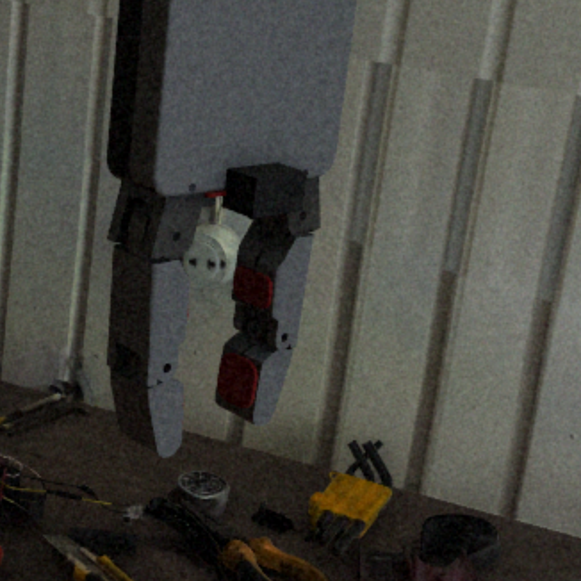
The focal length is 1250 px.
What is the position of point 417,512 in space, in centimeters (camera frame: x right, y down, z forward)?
(10.7, 18.6, 105.7)

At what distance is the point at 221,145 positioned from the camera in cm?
66.7

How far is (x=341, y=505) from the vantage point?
99.6cm

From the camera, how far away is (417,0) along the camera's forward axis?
38.60 inches

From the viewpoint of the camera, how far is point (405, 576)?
95.7cm

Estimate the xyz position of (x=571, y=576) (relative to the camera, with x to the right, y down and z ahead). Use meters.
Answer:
(0.219, 0.223, 0.991)

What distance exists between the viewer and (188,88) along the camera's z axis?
636mm

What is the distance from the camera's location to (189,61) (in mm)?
631

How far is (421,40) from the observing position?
98.8 centimetres

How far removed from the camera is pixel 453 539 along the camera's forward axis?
102.0 cm

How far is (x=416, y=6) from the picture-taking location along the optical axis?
3.222ft
